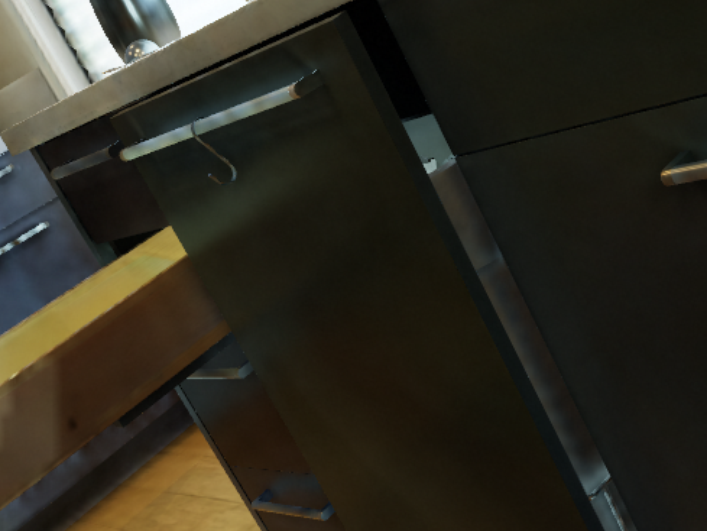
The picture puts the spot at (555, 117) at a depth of 0.833 m.
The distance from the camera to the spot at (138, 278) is 1.512 m.
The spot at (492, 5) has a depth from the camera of 0.816 m.
